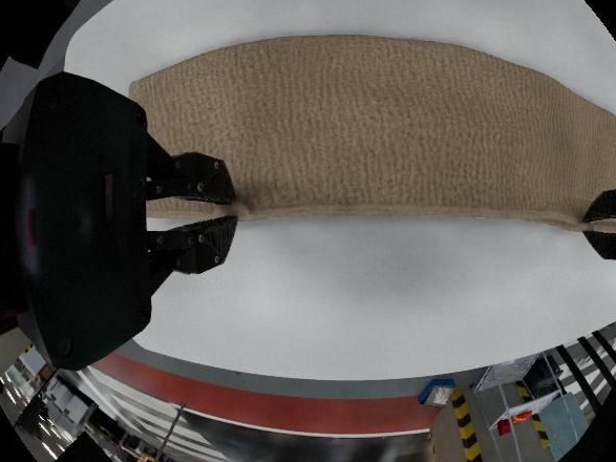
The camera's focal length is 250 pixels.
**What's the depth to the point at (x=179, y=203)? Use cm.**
It's 21.9 cm away.

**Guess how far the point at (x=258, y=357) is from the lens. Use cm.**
The point at (x=258, y=357) sits about 32.5 cm away.

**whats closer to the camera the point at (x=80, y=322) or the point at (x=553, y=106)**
It's the point at (x=80, y=322).

